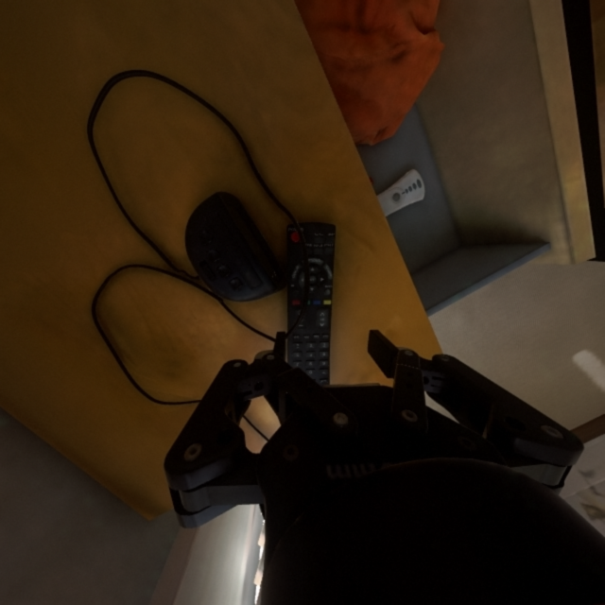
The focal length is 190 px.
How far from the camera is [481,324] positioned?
109.8 centimetres

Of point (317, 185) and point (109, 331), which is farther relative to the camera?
point (109, 331)

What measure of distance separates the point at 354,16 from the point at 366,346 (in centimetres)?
41.9

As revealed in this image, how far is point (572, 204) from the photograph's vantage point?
26.1 cm

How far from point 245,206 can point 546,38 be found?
15.22 inches

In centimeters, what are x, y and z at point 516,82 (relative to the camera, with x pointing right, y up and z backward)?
(27.4, 28.1, -24.3)

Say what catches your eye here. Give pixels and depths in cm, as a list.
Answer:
- white remote control (415, 186): 37.4 cm

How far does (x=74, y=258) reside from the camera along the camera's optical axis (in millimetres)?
193

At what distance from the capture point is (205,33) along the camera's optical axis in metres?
0.156

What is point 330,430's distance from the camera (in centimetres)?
6.5

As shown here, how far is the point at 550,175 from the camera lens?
0.259 m

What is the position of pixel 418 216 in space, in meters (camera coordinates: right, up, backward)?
(0.258, 0.192, -0.422)

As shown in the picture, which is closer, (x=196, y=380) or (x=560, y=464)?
(x=560, y=464)

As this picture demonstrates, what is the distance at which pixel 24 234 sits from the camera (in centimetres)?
18.5

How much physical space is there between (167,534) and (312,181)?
1.808ft

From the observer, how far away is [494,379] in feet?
3.949

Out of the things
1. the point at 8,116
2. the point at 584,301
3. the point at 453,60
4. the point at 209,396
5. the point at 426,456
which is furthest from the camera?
the point at 584,301

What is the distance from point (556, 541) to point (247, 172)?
0.787 feet
